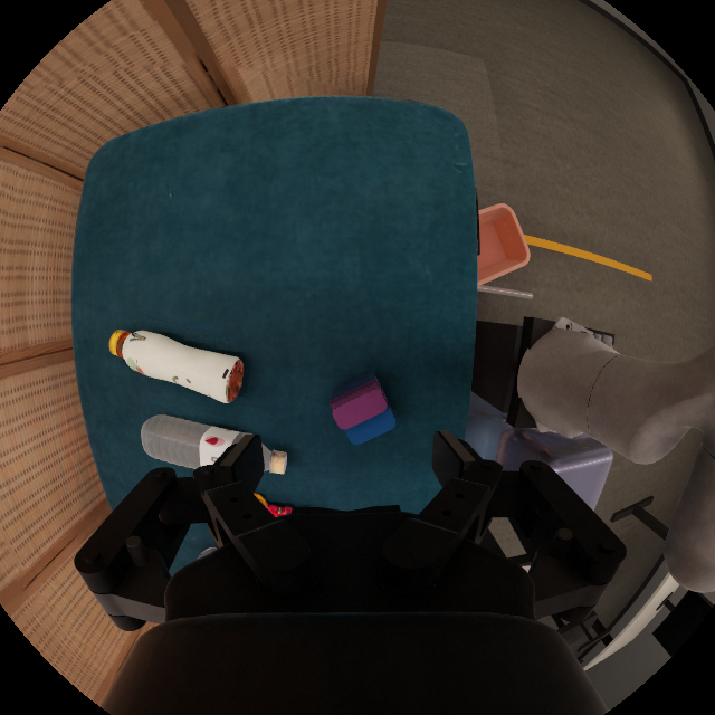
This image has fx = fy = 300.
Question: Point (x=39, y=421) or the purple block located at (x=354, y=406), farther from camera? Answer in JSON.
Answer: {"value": "point (x=39, y=421)"}

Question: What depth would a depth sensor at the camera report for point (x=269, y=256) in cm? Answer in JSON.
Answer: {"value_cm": 37.9}

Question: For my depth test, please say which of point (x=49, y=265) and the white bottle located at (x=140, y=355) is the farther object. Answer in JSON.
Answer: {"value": "point (x=49, y=265)"}

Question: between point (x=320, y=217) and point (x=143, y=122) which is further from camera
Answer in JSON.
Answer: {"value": "point (x=143, y=122)"}

